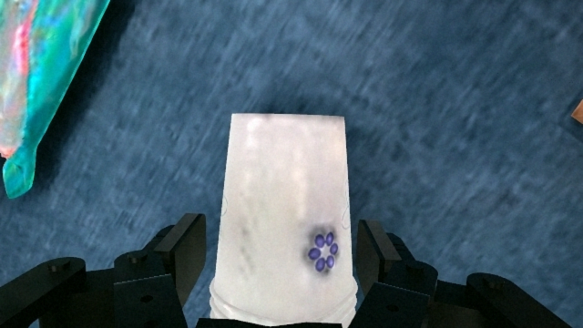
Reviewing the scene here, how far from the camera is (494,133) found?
7.98 inches

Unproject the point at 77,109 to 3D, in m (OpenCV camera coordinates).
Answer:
(-0.113, -0.029, 0.205)

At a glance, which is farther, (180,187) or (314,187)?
(180,187)

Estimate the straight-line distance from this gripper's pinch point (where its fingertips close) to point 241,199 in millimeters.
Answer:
24

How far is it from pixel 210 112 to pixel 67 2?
79 mm

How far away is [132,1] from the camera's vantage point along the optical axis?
0.19 m

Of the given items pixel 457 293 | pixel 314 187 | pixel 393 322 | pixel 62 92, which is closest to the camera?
pixel 393 322

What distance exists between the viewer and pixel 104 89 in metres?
0.20

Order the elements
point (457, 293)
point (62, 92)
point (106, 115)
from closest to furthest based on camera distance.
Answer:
point (457, 293) → point (62, 92) → point (106, 115)

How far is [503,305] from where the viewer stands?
0.295 ft

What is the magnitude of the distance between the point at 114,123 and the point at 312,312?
0.14 metres

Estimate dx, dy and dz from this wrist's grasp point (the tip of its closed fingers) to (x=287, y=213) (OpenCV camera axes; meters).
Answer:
(0.002, -0.011, 0.001)

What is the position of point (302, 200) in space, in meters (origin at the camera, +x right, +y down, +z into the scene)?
(0.004, 0.014, 0.153)

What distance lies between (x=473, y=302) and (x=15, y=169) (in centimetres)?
21.0

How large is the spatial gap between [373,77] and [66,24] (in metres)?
0.14

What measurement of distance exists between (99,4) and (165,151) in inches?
2.99

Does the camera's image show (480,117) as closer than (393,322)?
No

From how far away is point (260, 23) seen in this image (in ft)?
0.64

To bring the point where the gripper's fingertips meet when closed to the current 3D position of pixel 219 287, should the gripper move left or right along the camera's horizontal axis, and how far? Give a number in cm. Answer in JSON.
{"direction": "left", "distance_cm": 2.7}

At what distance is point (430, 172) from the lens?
0.682 feet

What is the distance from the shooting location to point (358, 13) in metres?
0.19

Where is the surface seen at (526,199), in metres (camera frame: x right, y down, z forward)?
(0.126, 0.019, 0.210)

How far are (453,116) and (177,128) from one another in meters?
0.14

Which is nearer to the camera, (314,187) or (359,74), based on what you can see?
(314,187)

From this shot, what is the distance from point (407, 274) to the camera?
0.10m

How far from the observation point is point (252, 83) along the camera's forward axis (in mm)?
200

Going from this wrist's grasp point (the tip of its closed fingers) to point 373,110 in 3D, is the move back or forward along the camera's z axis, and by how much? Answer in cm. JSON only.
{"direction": "forward", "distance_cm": 5.1}
